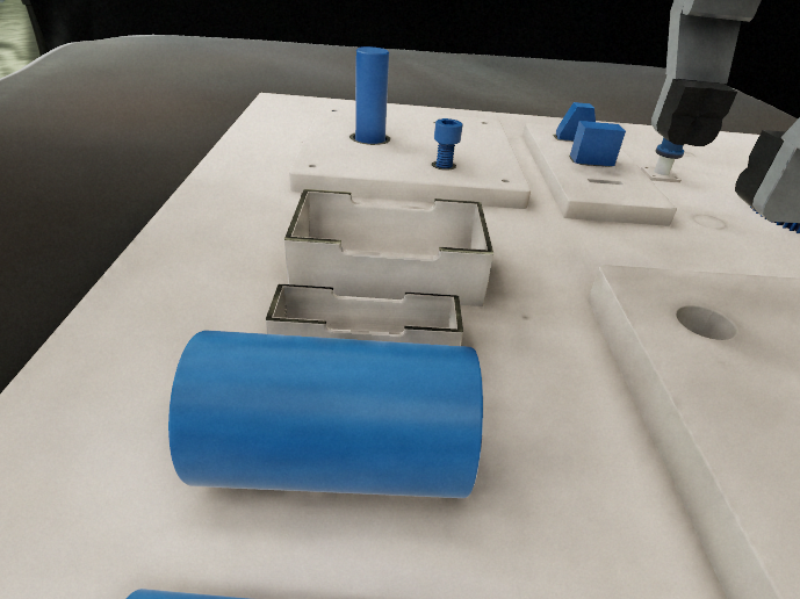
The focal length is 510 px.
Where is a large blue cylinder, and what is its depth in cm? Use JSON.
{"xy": [298, 423], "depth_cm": 9.4}
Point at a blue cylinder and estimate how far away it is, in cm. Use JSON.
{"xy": [367, 102], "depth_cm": 25.3}
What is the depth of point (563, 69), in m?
0.524
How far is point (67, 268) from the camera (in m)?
0.186
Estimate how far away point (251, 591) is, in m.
0.096
